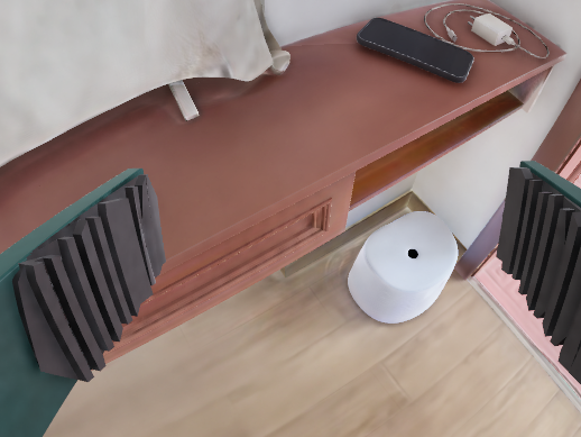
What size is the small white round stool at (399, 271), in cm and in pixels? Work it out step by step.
Real span: about 34.2 cm
Edges: (374, 318), (432, 213)
Span in pixels = sqrt((432 - 374)^2 + (318 - 213)^2) = 120 px
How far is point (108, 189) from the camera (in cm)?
6.7
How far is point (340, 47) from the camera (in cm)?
52.2
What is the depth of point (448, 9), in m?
0.63
